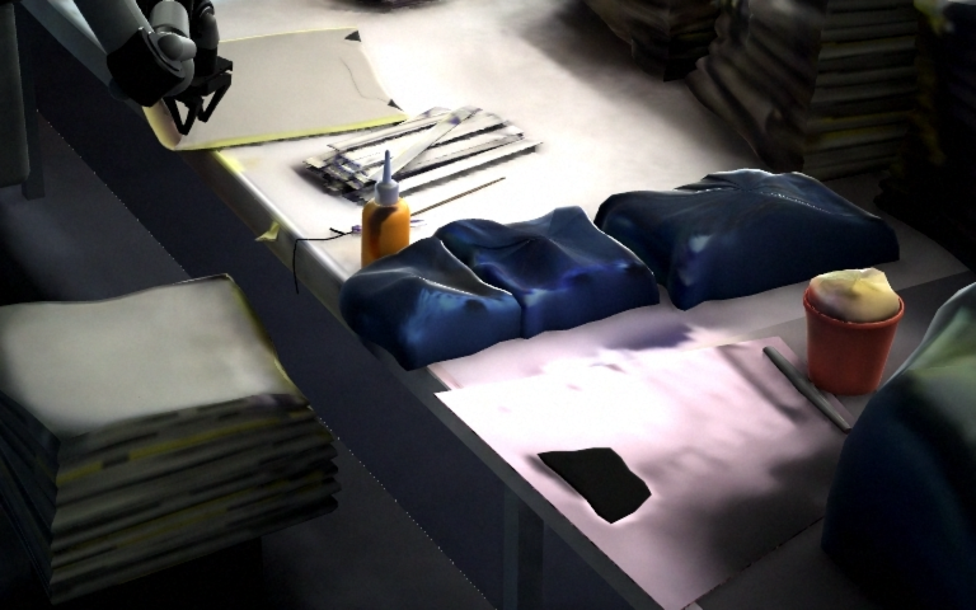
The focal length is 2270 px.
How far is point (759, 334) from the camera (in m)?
2.971
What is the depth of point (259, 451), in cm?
305.4
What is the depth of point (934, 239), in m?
3.207
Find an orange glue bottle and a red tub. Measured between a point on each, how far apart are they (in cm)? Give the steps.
Orange glue bottle: at (378, 243), depth ≈ 306.8 cm
Red tub: at (847, 356), depth ≈ 279.5 cm
Offset across the image ≈ 61.0 cm
Depth offset = 306.8 − 279.5 = 27.3 cm
Distance = √(offset across the image² + depth offset²) = √(61.0² + 27.3²) = 66.8 cm
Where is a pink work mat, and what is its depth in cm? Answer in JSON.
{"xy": [714, 446], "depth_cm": 272.4}
